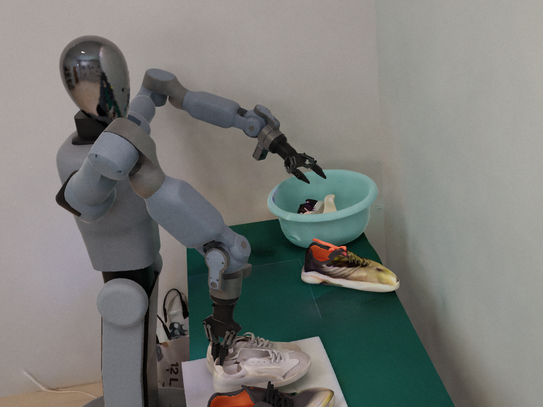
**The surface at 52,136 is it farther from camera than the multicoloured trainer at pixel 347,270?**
Yes.

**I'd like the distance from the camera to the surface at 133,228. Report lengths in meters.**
2.02

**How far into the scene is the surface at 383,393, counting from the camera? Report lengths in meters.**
1.81

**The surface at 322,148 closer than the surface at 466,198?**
No.

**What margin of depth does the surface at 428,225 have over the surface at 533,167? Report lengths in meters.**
0.84

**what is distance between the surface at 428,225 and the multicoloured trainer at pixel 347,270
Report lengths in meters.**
0.31

